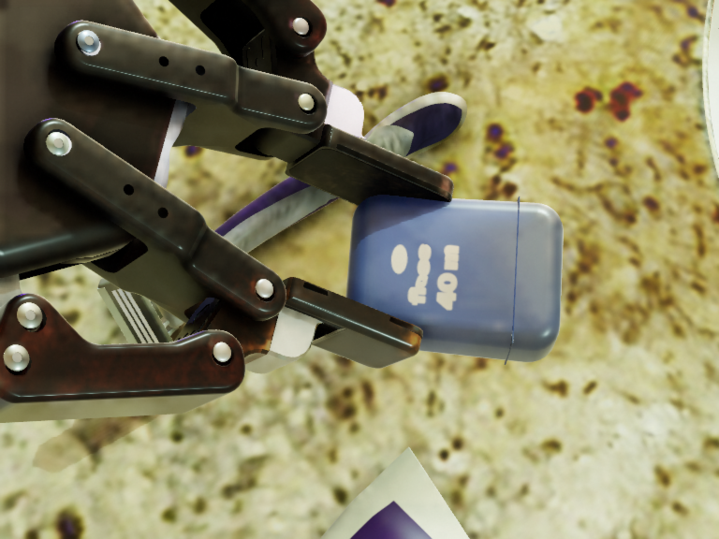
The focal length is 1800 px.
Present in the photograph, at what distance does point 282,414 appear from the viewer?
532 millimetres

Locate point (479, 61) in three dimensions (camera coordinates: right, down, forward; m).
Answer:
(0.038, -0.067, 0.575)

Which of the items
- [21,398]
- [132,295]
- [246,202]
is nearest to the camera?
[21,398]

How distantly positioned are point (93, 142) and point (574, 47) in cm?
22.9

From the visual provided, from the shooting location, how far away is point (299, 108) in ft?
1.39

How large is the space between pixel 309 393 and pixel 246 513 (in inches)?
1.59

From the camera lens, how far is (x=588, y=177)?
1.829 feet

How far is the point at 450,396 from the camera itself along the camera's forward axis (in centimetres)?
53.2

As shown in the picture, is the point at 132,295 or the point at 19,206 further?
the point at 132,295

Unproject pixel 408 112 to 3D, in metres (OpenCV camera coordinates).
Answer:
(0.015, -0.048, 0.553)

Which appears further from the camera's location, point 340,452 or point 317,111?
point 340,452

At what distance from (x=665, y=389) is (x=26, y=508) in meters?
0.19

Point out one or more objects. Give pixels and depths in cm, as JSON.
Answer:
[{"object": "shaving razor", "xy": [438, 109], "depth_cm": 55.3}, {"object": "blue dental floss box", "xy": [432, 265], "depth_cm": 43.6}]

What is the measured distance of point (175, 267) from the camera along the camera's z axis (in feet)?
1.31

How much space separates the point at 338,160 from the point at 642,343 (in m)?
0.14

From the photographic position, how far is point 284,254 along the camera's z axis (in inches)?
21.74

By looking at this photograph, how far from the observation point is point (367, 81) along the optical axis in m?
0.57

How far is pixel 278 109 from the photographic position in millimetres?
420
